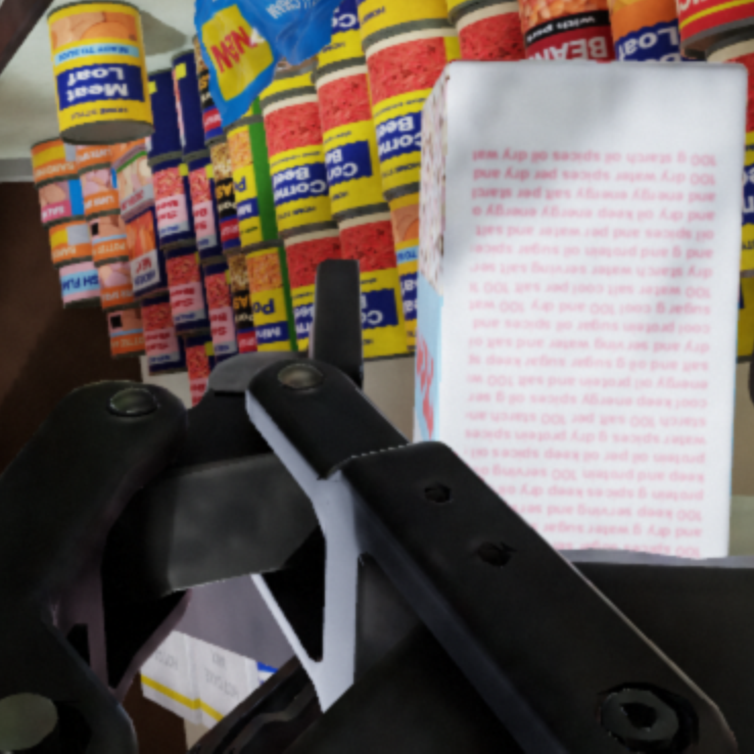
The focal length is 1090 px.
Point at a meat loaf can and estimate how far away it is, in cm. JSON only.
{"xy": [88, 92], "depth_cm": 73.5}
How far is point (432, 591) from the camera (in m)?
0.08
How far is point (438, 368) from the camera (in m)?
0.15
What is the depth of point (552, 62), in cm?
14.4
